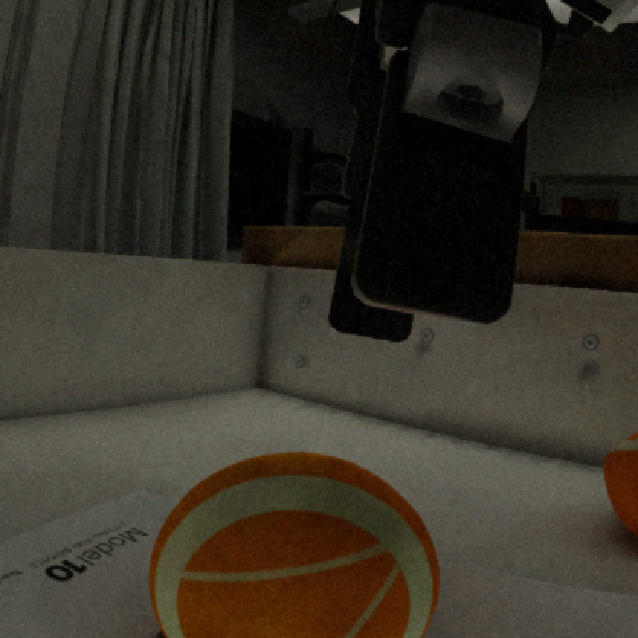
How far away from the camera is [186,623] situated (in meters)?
0.088

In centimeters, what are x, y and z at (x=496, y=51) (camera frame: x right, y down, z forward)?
(2.3, -3.3, 6.0)

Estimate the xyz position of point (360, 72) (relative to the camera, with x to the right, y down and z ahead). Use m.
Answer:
(0.012, -0.065, 0.135)

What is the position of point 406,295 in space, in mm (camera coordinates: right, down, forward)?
(11, -3, 70)

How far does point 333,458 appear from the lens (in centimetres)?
10.0

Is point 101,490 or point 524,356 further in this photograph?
point 524,356

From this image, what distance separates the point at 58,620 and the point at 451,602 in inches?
3.94

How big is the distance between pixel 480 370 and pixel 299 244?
0.167 metres

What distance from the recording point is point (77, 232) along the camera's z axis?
1588mm

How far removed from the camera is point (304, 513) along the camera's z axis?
8.9 centimetres

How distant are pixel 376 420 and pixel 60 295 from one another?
8.12 inches

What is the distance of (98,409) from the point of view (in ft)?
1.000

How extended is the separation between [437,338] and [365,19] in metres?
0.222

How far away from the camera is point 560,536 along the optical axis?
0.184 m

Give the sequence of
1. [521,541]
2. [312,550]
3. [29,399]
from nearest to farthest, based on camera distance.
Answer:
[312,550]
[521,541]
[29,399]

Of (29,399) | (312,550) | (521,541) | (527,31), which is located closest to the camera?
(527,31)

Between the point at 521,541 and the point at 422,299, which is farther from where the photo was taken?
the point at 521,541

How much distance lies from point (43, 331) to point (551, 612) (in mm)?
268

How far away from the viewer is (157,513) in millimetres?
175

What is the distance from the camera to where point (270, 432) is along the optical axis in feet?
0.990

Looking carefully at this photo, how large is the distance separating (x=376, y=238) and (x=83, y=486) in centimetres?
17.9

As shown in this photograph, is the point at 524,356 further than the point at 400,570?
Yes

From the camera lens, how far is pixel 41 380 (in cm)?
27.3
